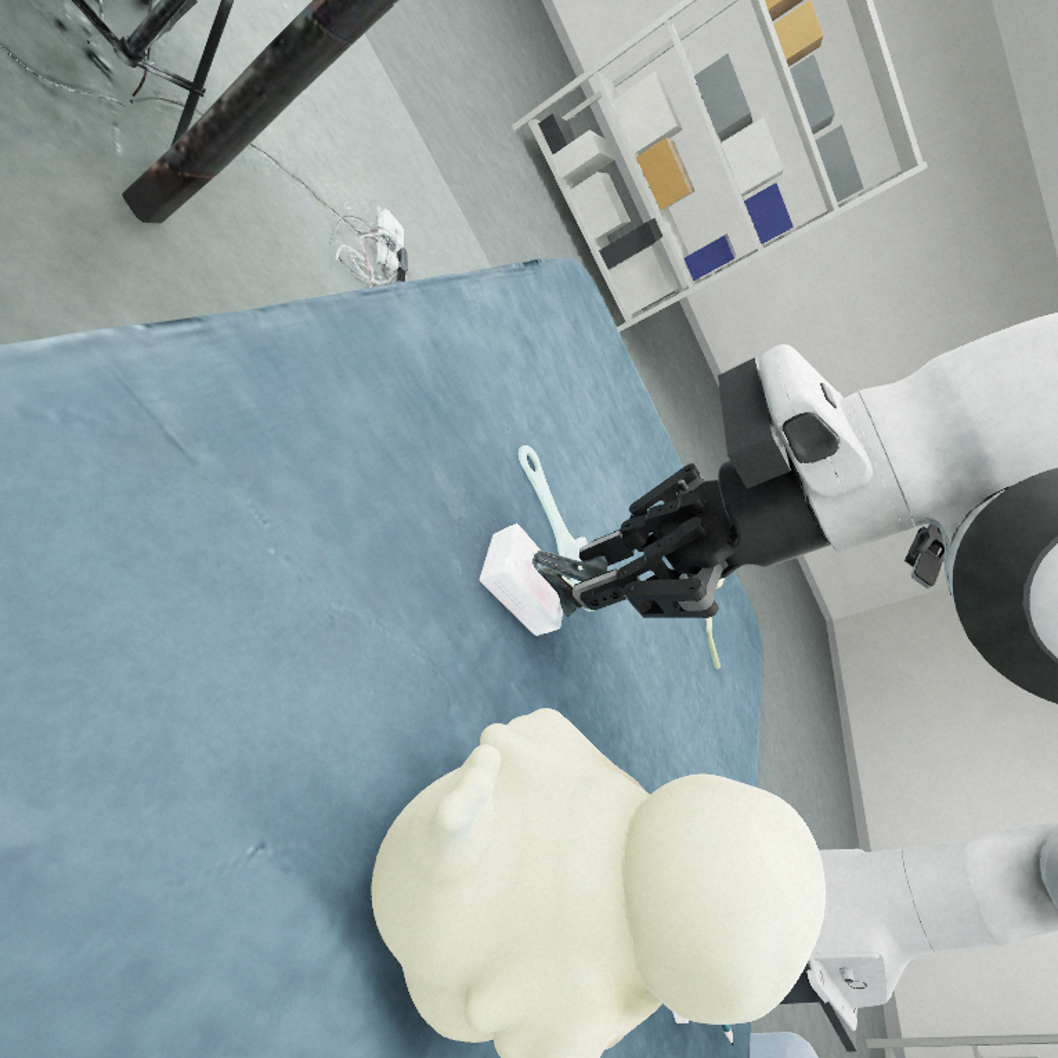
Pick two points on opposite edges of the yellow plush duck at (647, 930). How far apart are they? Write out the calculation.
Real size ≈ 17.2 cm
Edge pixels: (387, 831), (792, 986)
Size in the image = √((792 - 387)² + (986 - 831)²) = 434 px
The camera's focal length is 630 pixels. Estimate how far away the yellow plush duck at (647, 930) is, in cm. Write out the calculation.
Depth = focal length · real size / size in the image = 630 · 17.2 / 434 = 25.0 cm
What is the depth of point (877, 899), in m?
0.751
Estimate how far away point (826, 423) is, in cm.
33.2
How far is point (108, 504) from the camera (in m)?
0.256
